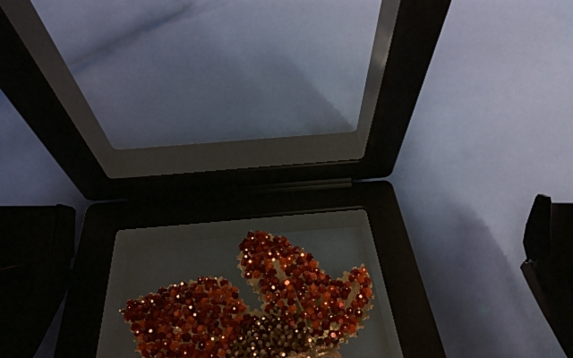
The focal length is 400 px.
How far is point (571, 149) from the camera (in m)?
0.112
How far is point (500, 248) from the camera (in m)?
0.095
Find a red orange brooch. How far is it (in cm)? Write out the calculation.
Position in the image: (289, 289)
Edge pixels: (146, 294), (373, 294)
Size in pixels = 373 − 146 = 227 px
Physical size ≈ 4.3 cm
Depth = focal length × physical size ÷ size in pixels = 400 × 4.3 ÷ 227 = 7.6 cm
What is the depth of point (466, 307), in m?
0.087
